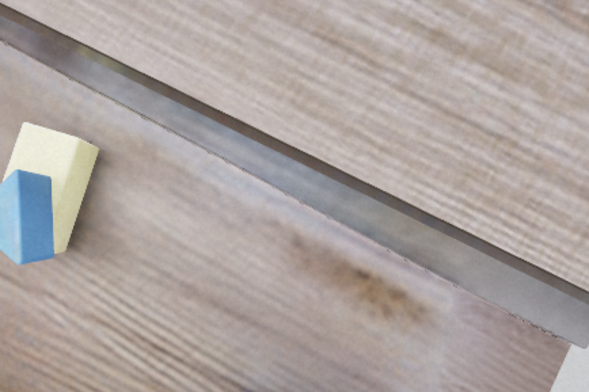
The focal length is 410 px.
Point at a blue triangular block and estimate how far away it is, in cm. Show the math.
Pixel: (21, 228)
Edges: (10, 173), (13, 260)
Apparent size = √((13 − 10)² + (260 − 173)²) = 87 px
True size ≈ 3.5 cm
Distance from the camera = focal length × true size / apparent size = 410 × 3.5 / 87 = 16.5 cm
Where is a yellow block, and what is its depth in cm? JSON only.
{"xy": [71, 164], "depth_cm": 19.9}
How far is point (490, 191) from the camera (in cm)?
9.5
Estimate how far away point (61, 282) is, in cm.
22.3
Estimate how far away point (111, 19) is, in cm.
9.9
